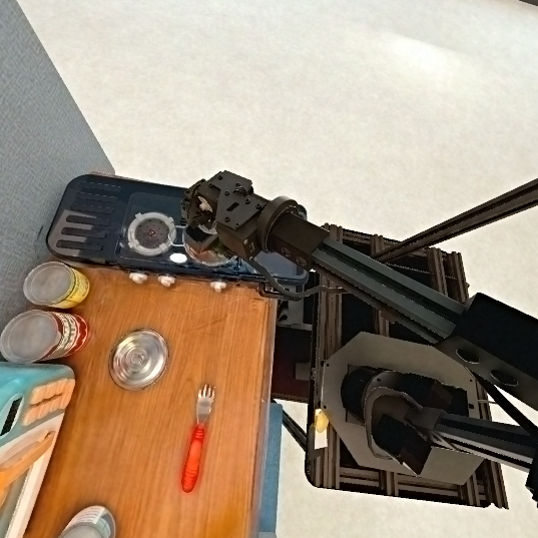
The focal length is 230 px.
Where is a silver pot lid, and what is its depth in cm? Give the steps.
Pixel: (125, 369)
Edge pixels: (119, 339), (159, 379)
Size in pixels = √((159 - 119)² + (379 - 339)²) = 57 px
Actual size ≈ 9.3 cm
Depth = focal length · actual size / size in pixels = 230 · 9.3 / 57 = 37.5 cm
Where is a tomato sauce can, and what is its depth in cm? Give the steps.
Pixel: (48, 332)
Edge pixels: (38, 309), (47, 359)
Size in pixels = √((47 - 38)² + (359 - 309)²) = 51 px
Actual size ≈ 6.8 cm
Depth = focal length · actual size / size in pixels = 230 · 6.8 / 51 = 30.7 cm
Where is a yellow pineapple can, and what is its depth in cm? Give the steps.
Pixel: (68, 284)
Edge pixels: (53, 306), (60, 262)
Size in pixels = √((60 - 53)² + (306 - 262)²) = 45 px
Actual size ≈ 6.7 cm
Depth = focal length · actual size / size in pixels = 230 · 6.7 / 45 = 34.2 cm
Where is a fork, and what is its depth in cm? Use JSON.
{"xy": [195, 442], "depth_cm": 34.9}
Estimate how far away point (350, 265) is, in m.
0.16
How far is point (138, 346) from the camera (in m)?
0.38
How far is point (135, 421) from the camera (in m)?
0.36
